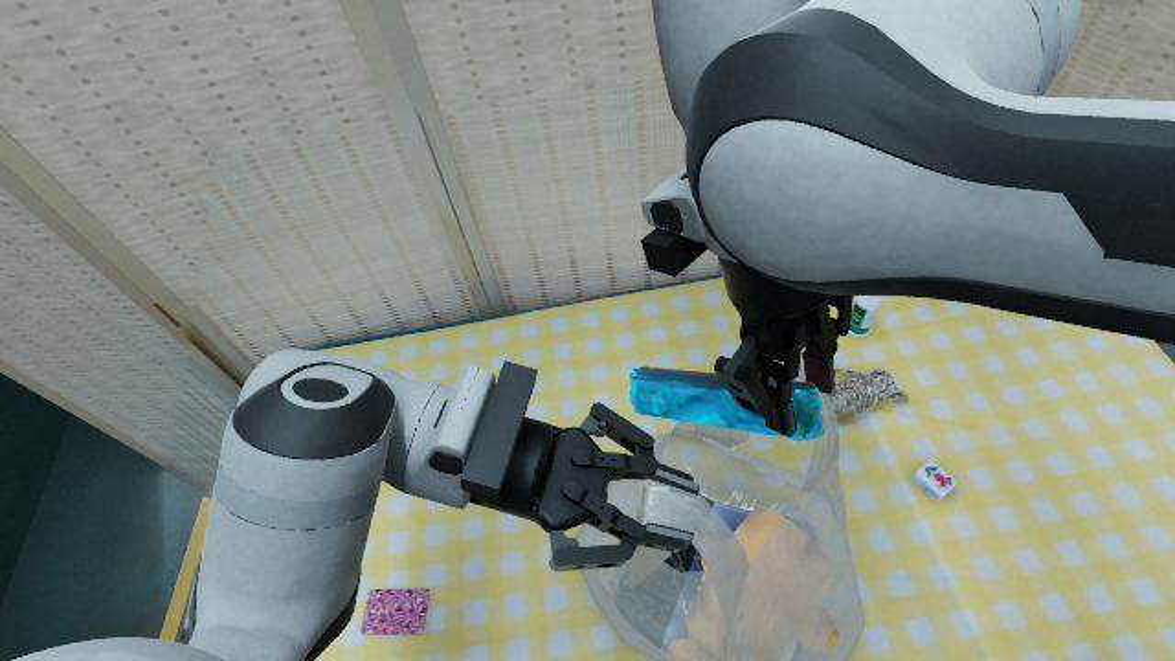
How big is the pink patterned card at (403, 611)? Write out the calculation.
Actual span ≈ 8.5 cm
Endpoints: (365, 611), (427, 611)
Apparent span = 427 - 365 = 62 px
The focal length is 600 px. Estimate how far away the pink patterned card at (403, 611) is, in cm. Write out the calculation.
Distance = focal length × actual span / apparent span = 600 × 8.5 / 62 = 82.3 cm
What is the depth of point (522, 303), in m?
1.15
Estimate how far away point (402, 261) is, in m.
1.01
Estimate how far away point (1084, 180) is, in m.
0.15
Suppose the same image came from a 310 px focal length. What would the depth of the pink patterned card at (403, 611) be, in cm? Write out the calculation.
Distance = focal length × actual span / apparent span = 310 × 8.5 / 62 = 42.5 cm
